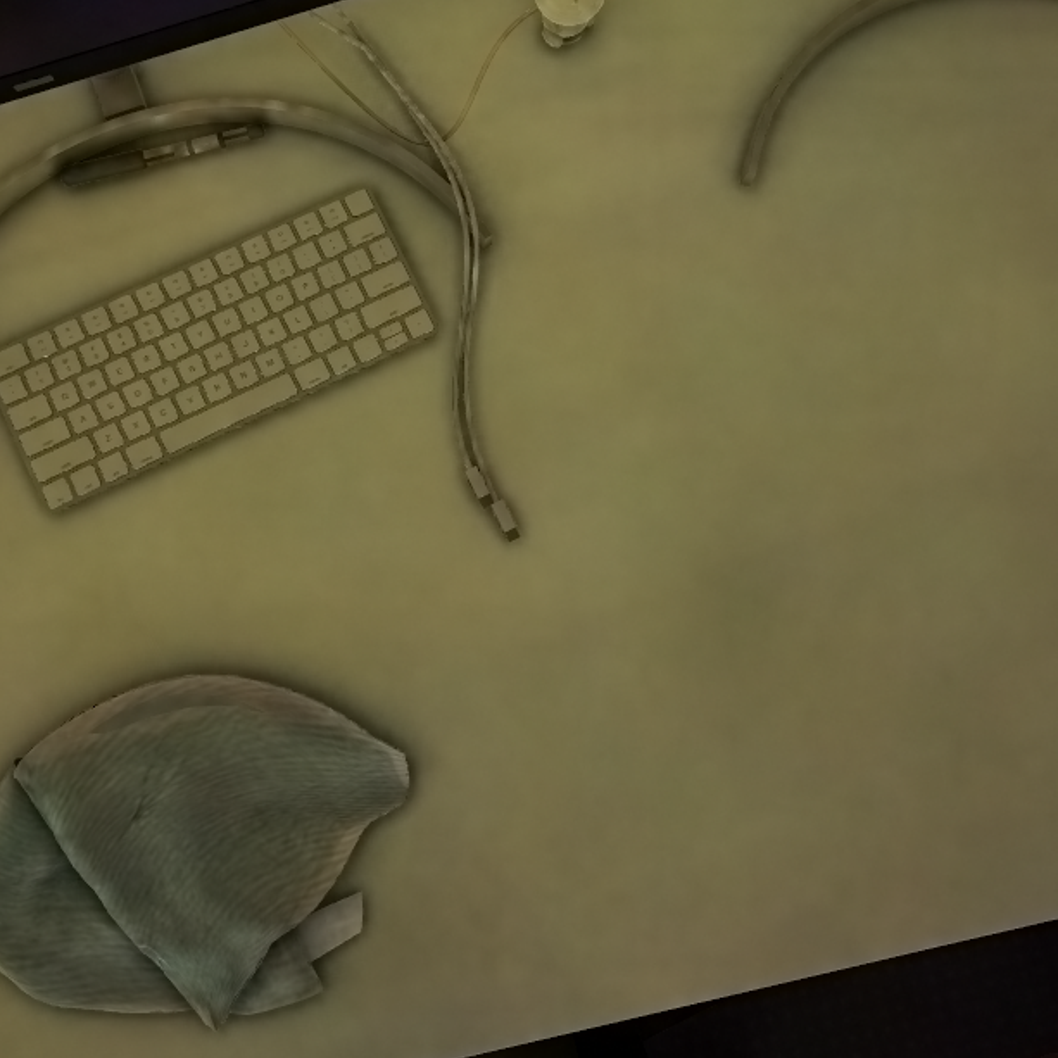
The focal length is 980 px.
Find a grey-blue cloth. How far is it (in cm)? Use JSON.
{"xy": [183, 844], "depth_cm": 56.7}
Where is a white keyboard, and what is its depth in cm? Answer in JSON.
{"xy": [161, 366], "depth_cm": 64.4}
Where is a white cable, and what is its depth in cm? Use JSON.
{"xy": [503, 515], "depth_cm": 63.3}
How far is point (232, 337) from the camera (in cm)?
64.8
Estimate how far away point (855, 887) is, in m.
0.604
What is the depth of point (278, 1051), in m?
0.577
